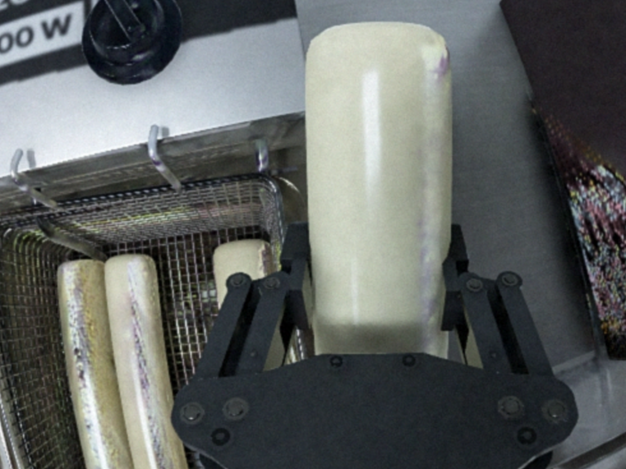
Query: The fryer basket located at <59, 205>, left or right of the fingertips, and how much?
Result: Close to 17.8 cm to the left.
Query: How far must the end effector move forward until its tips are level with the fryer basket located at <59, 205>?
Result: 6.8 cm along the approach axis.
